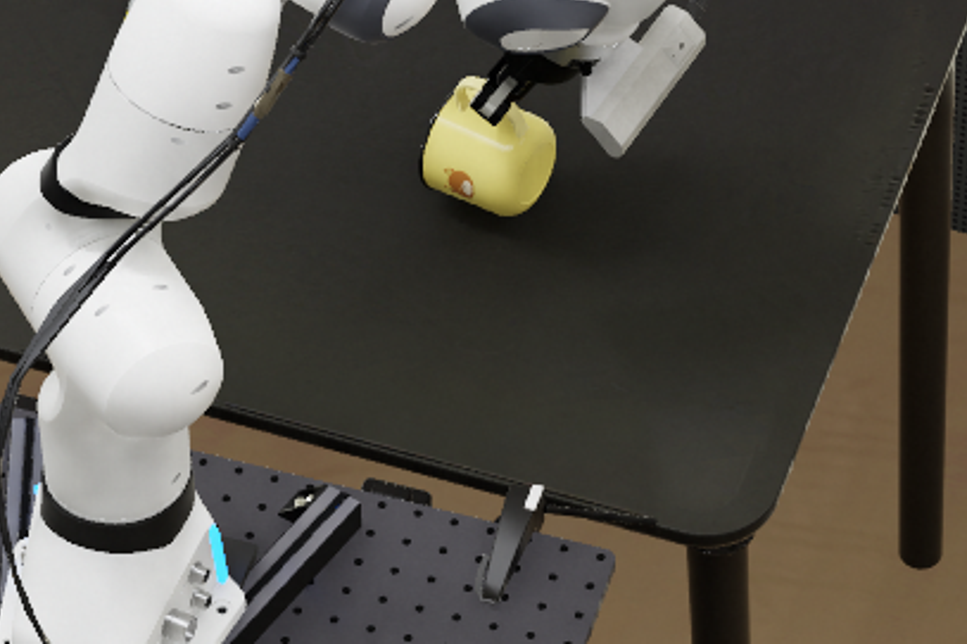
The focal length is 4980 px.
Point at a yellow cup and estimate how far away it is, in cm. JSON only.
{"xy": [526, 148], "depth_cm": 412.1}
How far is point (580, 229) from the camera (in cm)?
418.5
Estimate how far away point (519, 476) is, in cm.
400.0
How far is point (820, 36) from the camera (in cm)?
433.4
